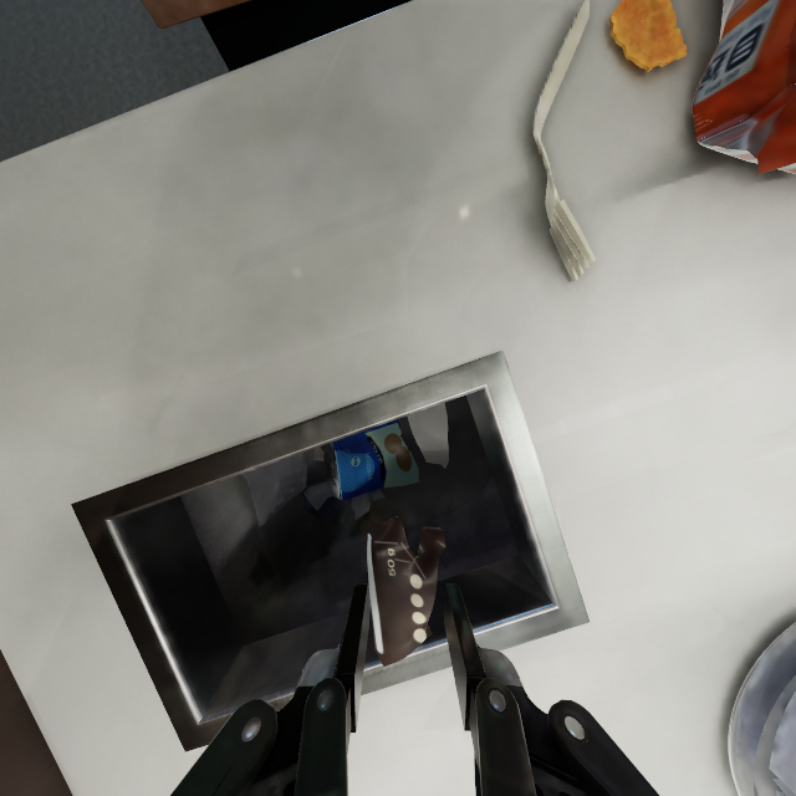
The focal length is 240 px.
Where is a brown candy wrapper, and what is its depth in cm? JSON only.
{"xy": [413, 578], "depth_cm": 11.5}
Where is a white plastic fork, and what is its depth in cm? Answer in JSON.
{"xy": [576, 255], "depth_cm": 12.8}
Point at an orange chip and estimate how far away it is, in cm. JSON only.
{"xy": [653, 40], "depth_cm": 13.1}
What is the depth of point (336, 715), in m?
0.067
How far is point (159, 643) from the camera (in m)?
0.159
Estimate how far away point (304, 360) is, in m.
0.148
